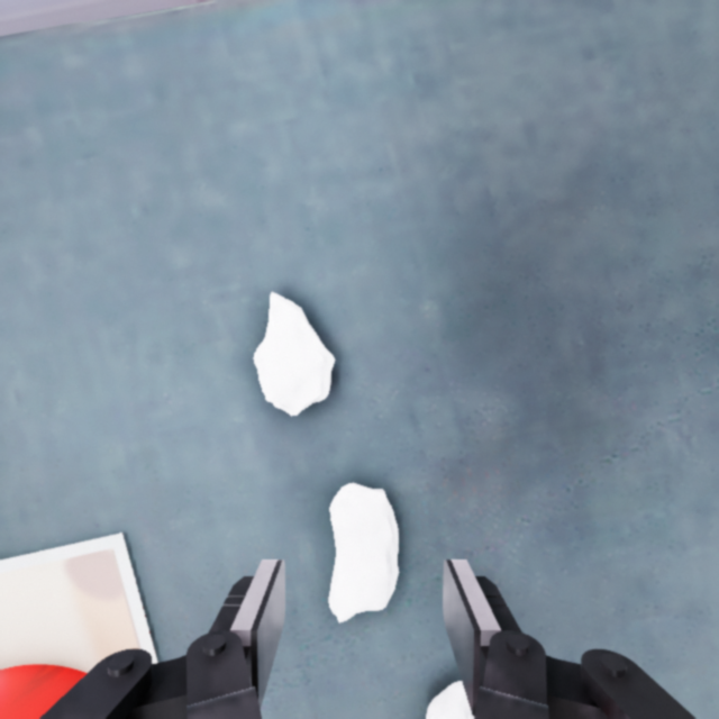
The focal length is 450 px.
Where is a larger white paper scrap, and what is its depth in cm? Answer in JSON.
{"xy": [373, 528], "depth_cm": 17.1}
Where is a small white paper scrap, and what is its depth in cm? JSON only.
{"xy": [308, 373], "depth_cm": 16.8}
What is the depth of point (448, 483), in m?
0.18
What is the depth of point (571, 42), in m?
0.17
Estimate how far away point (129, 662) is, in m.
0.10
